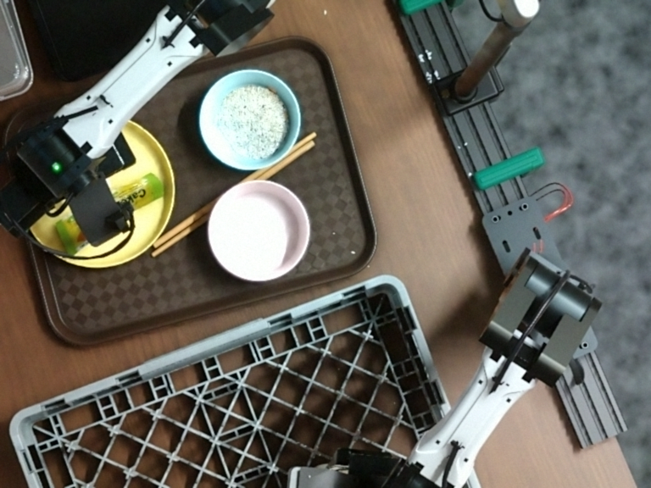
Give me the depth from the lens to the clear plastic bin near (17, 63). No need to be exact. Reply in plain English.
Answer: The clear plastic bin near (17, 63) is at a depth of 10 feet.
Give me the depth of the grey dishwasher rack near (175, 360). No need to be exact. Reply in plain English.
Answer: The grey dishwasher rack near (175, 360) is at a depth of 9 feet.
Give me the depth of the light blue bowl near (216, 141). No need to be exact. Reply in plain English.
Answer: The light blue bowl near (216, 141) is at a depth of 10 feet.
